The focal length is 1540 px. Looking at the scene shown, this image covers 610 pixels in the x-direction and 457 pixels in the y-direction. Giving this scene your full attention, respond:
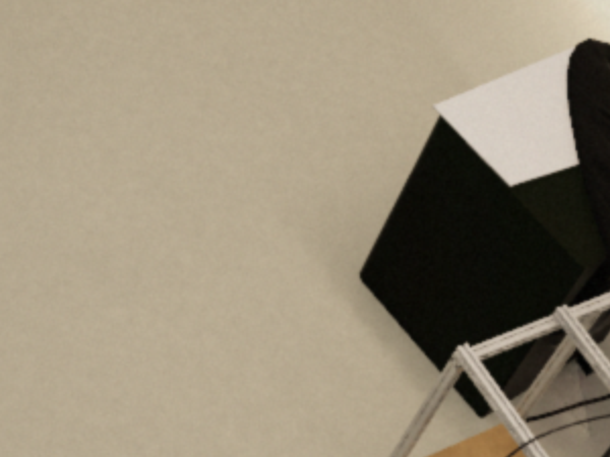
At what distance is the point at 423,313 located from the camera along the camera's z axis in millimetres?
3023

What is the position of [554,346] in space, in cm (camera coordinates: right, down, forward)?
(46.6, 22.1, 286.4)

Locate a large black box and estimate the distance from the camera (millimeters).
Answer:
[476, 277], 2863 millimeters

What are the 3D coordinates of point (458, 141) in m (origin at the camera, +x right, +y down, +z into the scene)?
(0.277, -0.158, 2.769)

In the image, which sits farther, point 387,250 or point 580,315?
point 387,250

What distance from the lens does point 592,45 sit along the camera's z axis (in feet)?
9.897

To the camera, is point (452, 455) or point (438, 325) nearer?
point (452, 455)

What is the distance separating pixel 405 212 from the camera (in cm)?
295.5

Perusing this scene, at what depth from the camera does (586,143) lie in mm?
2813

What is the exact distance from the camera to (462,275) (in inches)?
113.86

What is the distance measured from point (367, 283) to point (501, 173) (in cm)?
50.5

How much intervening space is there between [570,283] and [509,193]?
0.192 metres

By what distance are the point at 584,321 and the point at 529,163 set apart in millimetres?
357

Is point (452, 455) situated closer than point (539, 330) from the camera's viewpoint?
No

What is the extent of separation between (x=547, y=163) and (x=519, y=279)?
217 mm

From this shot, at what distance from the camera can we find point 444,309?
2.970m

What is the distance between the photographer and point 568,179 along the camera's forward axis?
277.3cm

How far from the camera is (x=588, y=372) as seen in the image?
10.301 ft
